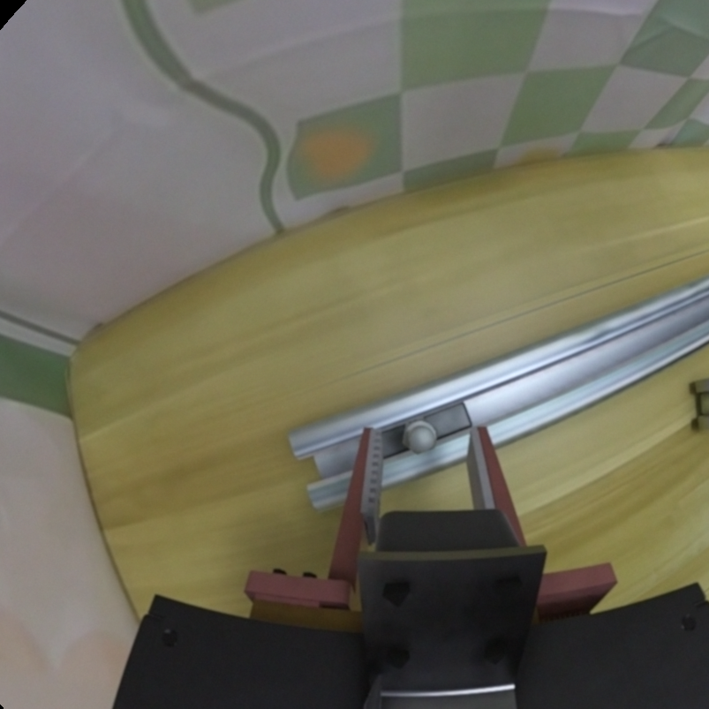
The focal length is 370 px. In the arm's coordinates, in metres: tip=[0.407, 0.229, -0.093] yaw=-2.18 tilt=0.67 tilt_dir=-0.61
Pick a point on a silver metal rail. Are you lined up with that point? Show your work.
Silver metal rail: at (498, 386)
Going straight down, the gripper lands at: (424, 445)
Offset right in the picture: about 0.047 m
Offset up in the picture: about 0.029 m
Picture right, in the arm's axes = (cos(yaw), sin(yaw)) = (cos(-2.18), sin(-2.18)) = (-0.572, -0.820)
Picture up, in the arm's axes = (-sin(yaw), cos(yaw)) = (0.820, -0.572)
Move = offset right * picture right + offset up * picture up = 0.047 * (-0.572, -0.820) + 0.029 * (0.820, -0.572) = (-0.003, -0.055) m
Goal = tip + move = (0.407, 0.229) + (-0.003, -0.055) = (0.404, 0.174) m
Length of the move = sqrt((-0.003)^2 + (-0.055)^2) = 0.055 m
Lined up (within 0.02 m)? 0.055 >= 0.02, so no
